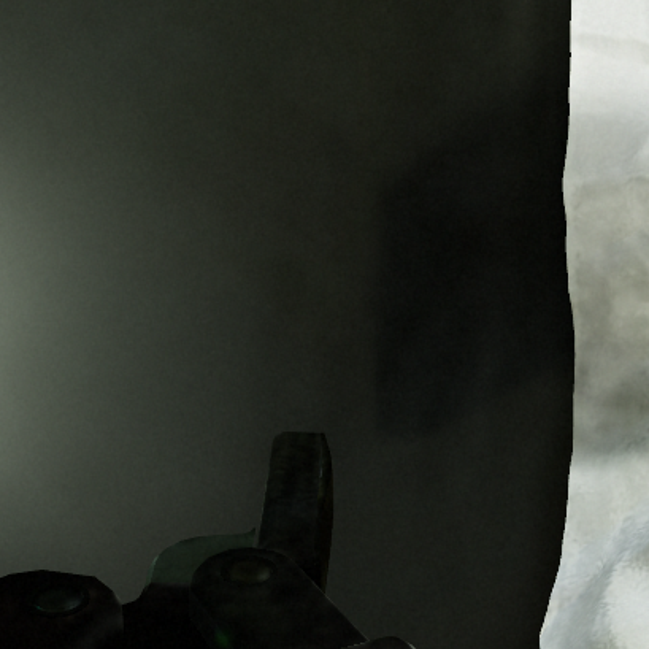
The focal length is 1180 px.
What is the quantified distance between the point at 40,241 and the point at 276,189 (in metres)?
0.038

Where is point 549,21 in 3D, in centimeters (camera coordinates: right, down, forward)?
(3.3, -4.5, 17.2)

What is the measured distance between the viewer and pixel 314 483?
0.480ft

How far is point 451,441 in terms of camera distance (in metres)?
0.193

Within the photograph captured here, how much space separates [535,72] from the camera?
17.5 cm

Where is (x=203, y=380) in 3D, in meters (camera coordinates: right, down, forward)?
(-0.019, 0.009, 0.190)

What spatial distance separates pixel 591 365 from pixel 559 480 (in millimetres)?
38

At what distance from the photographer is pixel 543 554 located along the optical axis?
0.199 meters

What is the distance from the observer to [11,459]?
19.4cm

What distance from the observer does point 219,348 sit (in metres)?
0.188

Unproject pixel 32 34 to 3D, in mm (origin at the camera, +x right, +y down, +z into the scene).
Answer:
(-43, -43, 174)

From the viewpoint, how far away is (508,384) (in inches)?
7.47

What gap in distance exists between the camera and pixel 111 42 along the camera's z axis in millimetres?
174

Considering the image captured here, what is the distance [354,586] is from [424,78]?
0.086 m

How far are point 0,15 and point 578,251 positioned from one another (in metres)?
0.091

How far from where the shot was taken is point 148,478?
195mm
